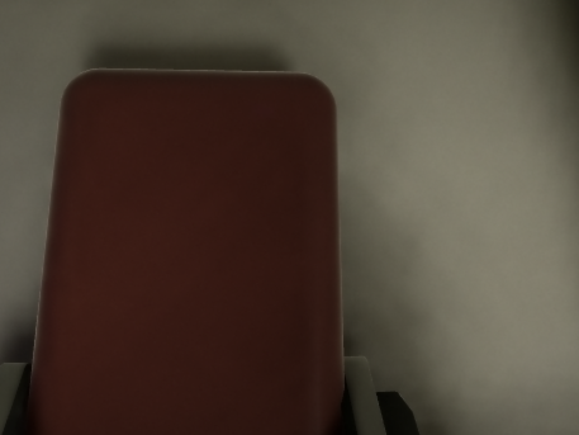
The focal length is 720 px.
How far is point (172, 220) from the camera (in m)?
0.13
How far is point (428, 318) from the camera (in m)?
0.17
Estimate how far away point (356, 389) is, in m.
0.12
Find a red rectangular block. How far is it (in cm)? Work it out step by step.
Pixel: (210, 353)
Edges: (39, 292), (342, 292)
Span in the image = 342 - 39 = 303 px
True span ≈ 5.3 cm
Depth = focal length × true span / span in the image = 720 × 5.3 / 303 = 12.6 cm
